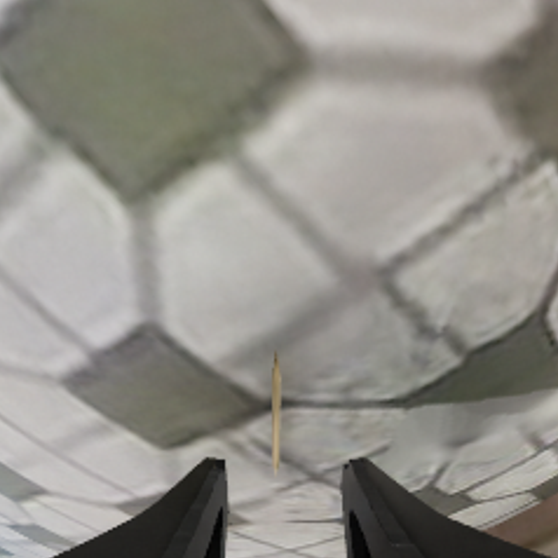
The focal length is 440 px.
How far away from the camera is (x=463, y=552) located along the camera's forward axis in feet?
0.167

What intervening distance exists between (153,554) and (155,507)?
0.052 ft

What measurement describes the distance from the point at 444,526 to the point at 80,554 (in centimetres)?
5.1

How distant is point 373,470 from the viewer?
0.297 feet

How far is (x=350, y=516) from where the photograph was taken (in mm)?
90

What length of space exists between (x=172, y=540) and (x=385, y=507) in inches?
1.36

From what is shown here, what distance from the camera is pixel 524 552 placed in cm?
4.7

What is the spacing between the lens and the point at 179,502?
0.072 m

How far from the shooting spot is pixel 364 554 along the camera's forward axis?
0.083m

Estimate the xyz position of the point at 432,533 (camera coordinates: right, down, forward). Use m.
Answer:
(0.022, 0.040, 0.058)

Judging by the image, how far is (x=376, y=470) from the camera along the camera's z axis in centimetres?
9.0

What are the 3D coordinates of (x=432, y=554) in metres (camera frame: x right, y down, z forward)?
(0.020, 0.040, 0.052)

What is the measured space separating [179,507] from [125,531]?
0.013 m

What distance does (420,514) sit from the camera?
65mm

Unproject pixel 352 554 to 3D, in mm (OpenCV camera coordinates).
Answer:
(15, 60, 83)

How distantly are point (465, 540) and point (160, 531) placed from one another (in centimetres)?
4.4

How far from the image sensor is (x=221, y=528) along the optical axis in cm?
8.8
